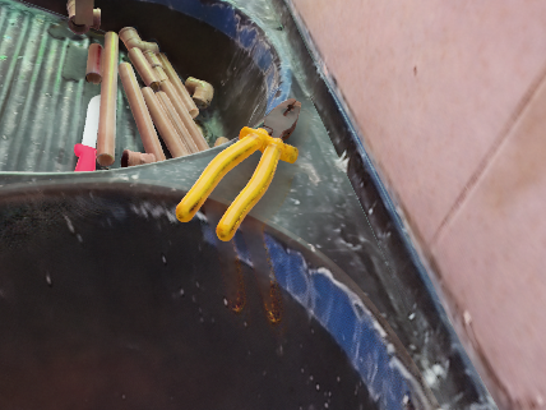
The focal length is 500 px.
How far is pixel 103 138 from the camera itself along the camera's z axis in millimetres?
549

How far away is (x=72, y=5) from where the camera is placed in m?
0.634

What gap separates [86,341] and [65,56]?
390mm

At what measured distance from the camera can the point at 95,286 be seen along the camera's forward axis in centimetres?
44.2

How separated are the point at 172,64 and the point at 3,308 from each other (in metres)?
0.460

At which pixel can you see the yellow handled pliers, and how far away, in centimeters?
(274, 132), 46.4 centimeters

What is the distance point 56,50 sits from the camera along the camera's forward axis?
645 mm

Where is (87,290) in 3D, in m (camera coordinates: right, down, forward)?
(-0.165, 0.076, 0.442)

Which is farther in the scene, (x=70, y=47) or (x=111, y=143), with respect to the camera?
(x=70, y=47)

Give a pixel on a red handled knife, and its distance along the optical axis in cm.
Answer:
[88, 139], 55.4 cm

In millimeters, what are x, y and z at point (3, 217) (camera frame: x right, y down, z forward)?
(-210, 10, 384)

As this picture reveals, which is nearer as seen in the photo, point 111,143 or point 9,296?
point 9,296

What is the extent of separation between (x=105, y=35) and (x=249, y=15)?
0.217m

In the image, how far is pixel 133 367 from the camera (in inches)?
18.18

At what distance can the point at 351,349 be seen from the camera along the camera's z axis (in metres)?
0.378

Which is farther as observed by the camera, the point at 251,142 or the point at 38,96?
the point at 38,96

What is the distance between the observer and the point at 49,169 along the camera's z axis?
50.7 cm

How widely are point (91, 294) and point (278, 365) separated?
0.178m

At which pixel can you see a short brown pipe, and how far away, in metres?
(151,82), 0.676 metres

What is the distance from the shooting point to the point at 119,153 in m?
0.573
